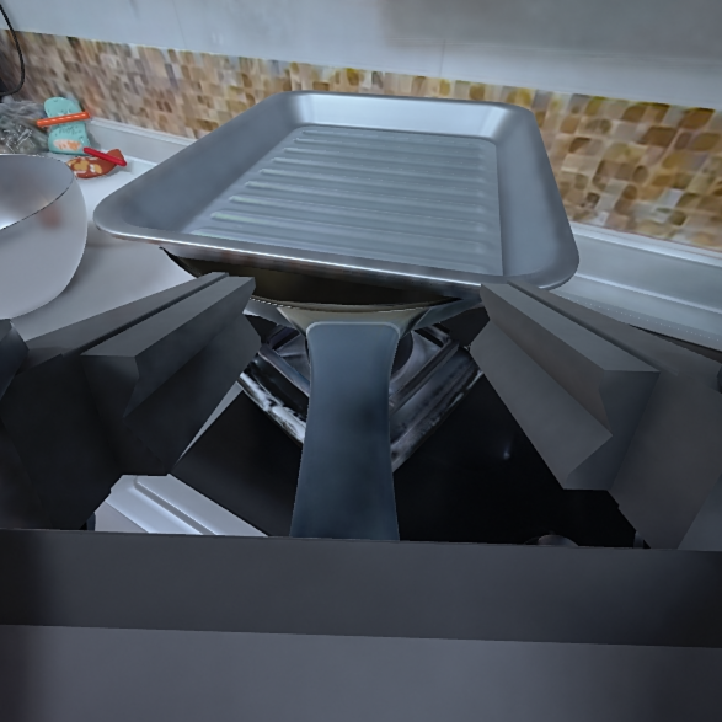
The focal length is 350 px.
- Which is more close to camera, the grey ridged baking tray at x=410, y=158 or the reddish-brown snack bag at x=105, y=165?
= grey ridged baking tray
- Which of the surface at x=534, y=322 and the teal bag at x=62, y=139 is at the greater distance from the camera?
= teal bag at x=62, y=139
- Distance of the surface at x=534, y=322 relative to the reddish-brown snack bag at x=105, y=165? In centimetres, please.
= 97.9
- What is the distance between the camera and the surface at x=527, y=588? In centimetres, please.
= 1.9
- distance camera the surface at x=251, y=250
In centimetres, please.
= 18.6
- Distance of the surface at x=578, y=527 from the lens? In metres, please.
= 0.281
